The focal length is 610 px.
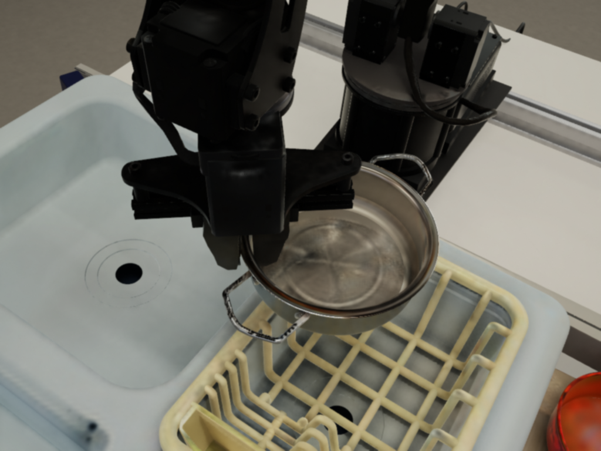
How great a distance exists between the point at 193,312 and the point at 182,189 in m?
0.177

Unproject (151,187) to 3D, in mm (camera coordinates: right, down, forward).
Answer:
(-62, -16, 253)

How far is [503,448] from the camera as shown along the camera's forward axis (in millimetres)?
304

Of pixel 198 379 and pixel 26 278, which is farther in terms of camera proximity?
pixel 26 278

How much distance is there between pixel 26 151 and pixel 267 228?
26.9 cm

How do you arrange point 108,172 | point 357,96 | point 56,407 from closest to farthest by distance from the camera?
point 56,407 < point 357,96 < point 108,172

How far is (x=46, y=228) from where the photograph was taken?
451 millimetres

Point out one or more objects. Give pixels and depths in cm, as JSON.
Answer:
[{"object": "pale yellow dish rack", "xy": [210, 428], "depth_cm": 31.1}, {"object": "silver metal pot", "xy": [393, 223], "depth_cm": 34.4}]

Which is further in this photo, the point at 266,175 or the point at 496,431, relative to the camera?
the point at 496,431

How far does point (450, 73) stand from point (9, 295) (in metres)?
0.341

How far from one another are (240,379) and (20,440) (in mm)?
120

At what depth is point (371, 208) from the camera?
1.151 ft

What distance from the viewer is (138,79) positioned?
206 millimetres

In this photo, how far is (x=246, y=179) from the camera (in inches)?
8.57

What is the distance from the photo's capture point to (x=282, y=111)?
223 mm

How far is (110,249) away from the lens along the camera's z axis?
0.444 m

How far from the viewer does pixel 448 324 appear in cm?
38.9

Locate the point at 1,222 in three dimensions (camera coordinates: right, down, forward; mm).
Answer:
(-214, -2, 437)
